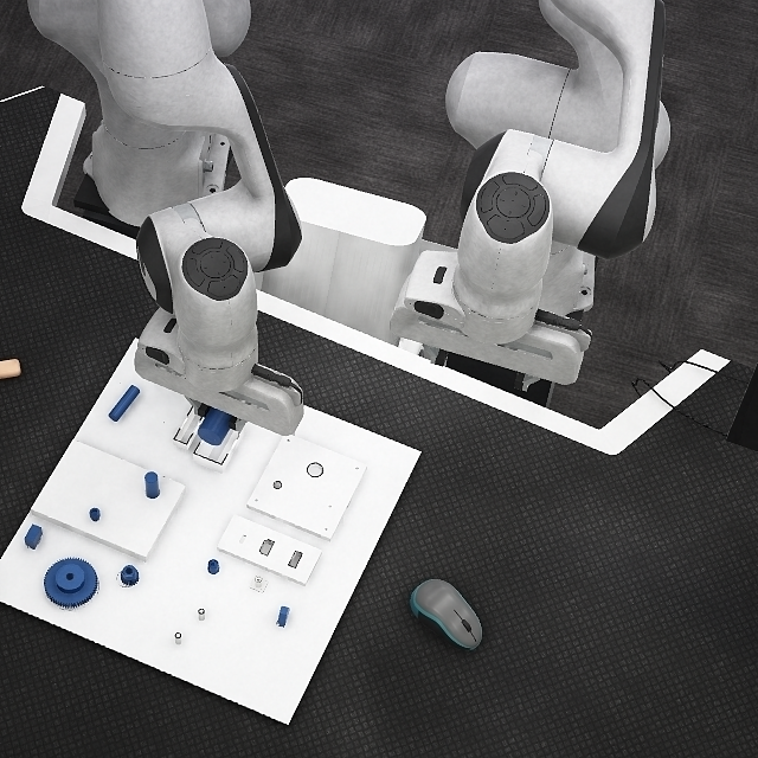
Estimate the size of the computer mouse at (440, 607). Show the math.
Actual size ≈ 9.5 cm
Edges: (419, 586), (478, 645)
Size in the image = √((478 - 419)² + (645 - 586)²) = 83 px
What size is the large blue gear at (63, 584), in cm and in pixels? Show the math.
Actual size ≈ 6.0 cm
Edges: (45, 591), (95, 574)
Size in the image = √((95 - 45)² + (591 - 574)²) = 53 px
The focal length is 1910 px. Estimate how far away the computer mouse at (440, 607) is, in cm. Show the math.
Distance from the camera = focal length × actual size / size in the image = 1910 × 9.5 / 83 = 218.6 cm
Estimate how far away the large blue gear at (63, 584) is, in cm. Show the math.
Distance from the camera = focal length × actual size / size in the image = 1910 × 6.0 / 53 = 216.2 cm
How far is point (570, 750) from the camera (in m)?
2.117
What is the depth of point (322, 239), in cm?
251.8
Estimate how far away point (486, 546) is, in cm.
224.7
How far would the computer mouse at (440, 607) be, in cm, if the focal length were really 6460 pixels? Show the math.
Distance from the camera = focal length × actual size / size in the image = 6460 × 9.5 / 83 = 739.4 cm
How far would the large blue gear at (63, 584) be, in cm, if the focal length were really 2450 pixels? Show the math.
Distance from the camera = focal length × actual size / size in the image = 2450 × 6.0 / 53 = 277.4 cm
